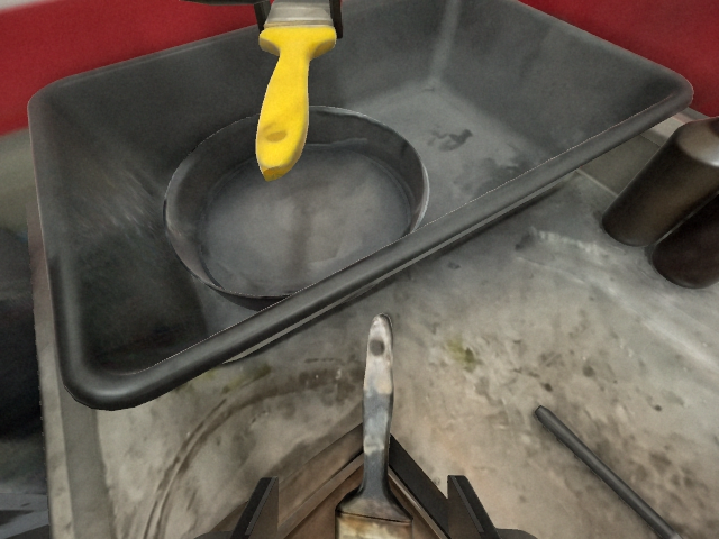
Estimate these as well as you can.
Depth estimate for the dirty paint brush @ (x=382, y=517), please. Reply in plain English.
I'd estimate 20.9 cm.
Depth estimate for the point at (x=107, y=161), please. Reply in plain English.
I'd estimate 37.6 cm.
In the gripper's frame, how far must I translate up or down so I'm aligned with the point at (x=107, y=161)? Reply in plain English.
Go 23.7 cm up.
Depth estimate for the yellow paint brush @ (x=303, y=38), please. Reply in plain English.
I'd estimate 20.6 cm.
